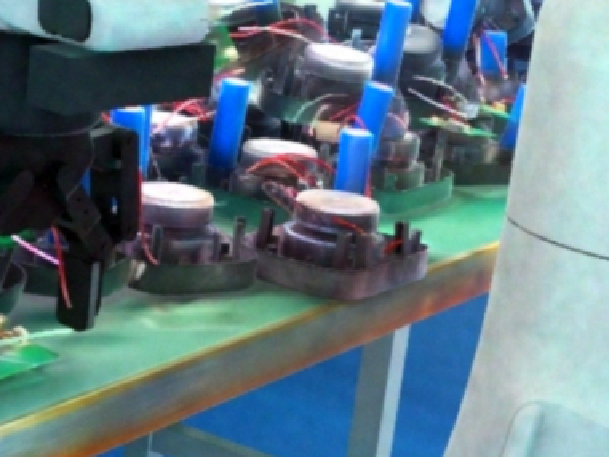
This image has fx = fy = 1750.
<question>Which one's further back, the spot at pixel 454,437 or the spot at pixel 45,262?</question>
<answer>The spot at pixel 45,262 sits farther back.</answer>
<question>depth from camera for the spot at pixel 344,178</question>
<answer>1116 millimetres, roughly.</answer>
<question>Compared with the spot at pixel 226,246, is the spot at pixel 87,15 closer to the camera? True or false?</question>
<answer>true</answer>
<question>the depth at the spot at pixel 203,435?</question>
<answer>Looks like 2283 millimetres.</answer>
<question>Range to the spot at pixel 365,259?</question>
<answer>Roughly 1053 millimetres from the viewpoint.</answer>
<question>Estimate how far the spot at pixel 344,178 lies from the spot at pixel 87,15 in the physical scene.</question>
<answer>approx 403 millimetres</answer>
